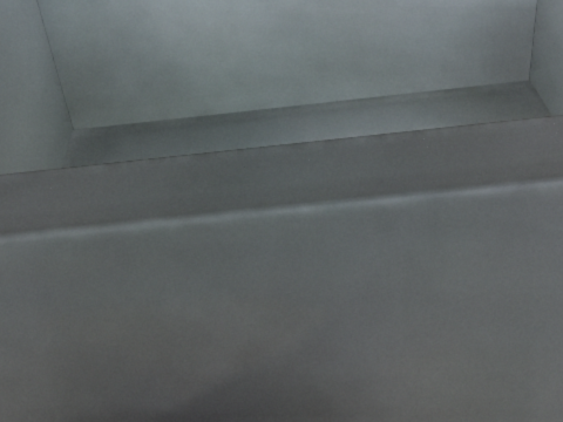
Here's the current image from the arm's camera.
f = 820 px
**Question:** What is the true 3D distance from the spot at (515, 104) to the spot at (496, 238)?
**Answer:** I'd say 406 mm.

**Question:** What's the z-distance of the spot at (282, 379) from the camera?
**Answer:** Estimated at 89 mm.

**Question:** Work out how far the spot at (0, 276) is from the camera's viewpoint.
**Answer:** 79 mm, roughly.

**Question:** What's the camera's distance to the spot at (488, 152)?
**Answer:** 80 mm from the camera.

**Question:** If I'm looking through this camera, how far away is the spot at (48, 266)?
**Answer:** Estimated at 78 mm.

